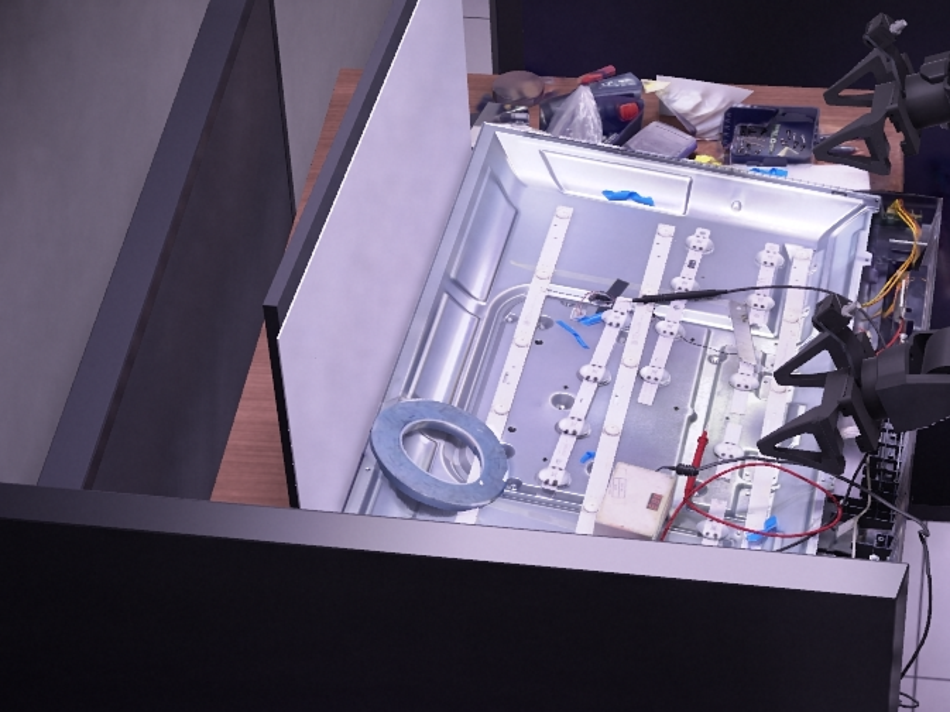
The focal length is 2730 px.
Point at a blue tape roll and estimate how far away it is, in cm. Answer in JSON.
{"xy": [493, 459], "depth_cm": 251.7}
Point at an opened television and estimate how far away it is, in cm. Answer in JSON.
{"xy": [452, 363], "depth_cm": 261.3}
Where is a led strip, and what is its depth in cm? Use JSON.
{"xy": [647, 373], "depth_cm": 263.4}
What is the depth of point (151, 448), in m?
2.58
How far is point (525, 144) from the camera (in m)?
2.87
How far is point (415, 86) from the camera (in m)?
2.56
